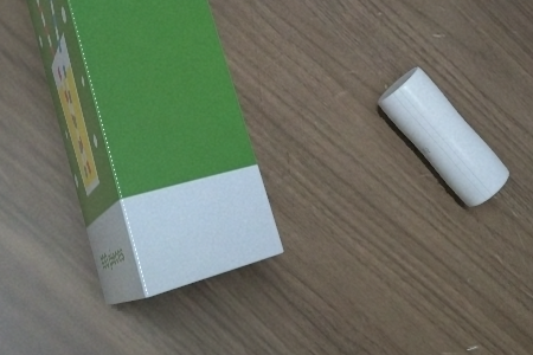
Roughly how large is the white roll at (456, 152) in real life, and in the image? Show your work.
Real span ≈ 8.2 cm
Edges: (395, 81), (493, 195)
Apparent span = √((493 − 395)² + (195 − 81)²) = 150 px
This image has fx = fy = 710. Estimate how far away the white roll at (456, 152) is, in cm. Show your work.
Distance = focal length × real span / apparent span = 710 × 8.2 / 150 = 38.8 cm
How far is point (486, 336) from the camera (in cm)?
39.1
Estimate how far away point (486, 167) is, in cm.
38.5
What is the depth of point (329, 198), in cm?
37.4
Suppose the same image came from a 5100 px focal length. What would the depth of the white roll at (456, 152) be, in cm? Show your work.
Distance = focal length × real span / apparent span = 5100 × 8.2 / 150 = 278.8 cm
